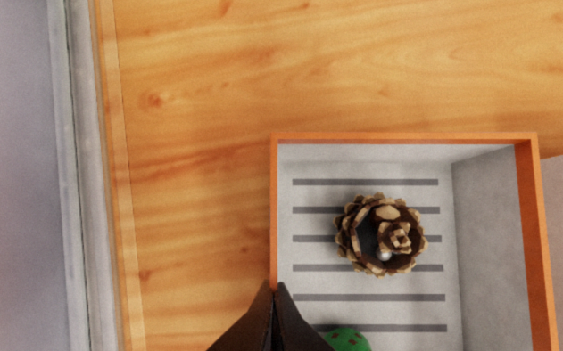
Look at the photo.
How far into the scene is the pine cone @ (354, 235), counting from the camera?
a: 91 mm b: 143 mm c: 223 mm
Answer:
b
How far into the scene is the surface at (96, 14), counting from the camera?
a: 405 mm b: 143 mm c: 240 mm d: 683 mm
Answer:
c
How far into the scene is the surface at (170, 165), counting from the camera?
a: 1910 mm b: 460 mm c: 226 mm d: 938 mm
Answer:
c
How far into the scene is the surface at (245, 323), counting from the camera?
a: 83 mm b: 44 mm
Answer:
a
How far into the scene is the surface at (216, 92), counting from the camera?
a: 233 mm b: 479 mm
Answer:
a
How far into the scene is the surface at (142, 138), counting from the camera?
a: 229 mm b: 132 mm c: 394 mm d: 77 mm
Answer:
a
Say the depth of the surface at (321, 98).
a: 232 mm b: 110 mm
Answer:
a
